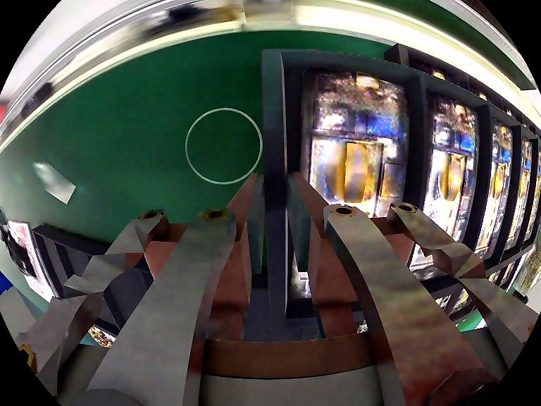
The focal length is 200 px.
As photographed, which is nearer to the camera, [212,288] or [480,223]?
[212,288]

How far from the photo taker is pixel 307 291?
0.449 ft

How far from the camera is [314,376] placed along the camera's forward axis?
0.052ft

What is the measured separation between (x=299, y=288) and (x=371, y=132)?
0.382 ft

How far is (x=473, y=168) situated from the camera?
10.9 centimetres

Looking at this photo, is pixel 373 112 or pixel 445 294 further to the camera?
pixel 445 294

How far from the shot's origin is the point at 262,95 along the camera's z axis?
93mm

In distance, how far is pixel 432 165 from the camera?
4.37 inches

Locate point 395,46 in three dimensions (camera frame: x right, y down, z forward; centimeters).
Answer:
(10.9, -13.6, 11.2)

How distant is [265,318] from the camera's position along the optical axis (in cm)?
20.6

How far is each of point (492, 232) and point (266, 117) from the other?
0.273m

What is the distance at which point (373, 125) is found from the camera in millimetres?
105

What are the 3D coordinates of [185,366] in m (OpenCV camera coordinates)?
(-0.008, 0.015, 0.013)

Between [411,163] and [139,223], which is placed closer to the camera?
[139,223]

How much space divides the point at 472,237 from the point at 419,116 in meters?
0.133

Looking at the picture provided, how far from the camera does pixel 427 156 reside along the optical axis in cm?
9.9

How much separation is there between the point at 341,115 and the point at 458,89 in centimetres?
10.6
